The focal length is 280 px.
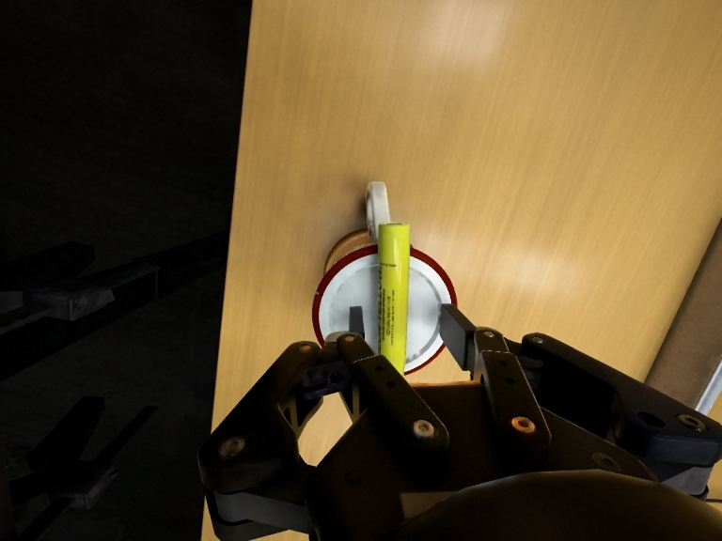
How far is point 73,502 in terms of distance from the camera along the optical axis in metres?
0.274

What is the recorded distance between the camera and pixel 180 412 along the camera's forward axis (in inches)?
45.52

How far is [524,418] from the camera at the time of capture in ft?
0.240

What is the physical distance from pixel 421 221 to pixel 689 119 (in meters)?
0.244

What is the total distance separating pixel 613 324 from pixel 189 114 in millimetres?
1122

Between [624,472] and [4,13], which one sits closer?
[624,472]

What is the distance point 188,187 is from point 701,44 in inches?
43.34

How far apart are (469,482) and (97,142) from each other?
1.263 m

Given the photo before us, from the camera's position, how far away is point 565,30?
220 mm

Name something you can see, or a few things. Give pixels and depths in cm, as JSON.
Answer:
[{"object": "yellow marker", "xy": [397, 331], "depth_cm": 15.9}]

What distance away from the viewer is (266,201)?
24.3 cm

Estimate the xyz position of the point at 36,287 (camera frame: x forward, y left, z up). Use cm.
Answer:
(22.3, 25.8, -1.4)

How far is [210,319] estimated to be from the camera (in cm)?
105.3

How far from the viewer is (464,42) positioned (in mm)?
218

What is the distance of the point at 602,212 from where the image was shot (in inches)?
10.22

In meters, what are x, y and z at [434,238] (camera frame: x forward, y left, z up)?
(0.258, -0.068, 0.030)

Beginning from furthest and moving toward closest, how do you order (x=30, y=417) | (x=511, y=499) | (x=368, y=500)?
(x=30, y=417) > (x=368, y=500) > (x=511, y=499)

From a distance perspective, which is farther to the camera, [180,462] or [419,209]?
[180,462]
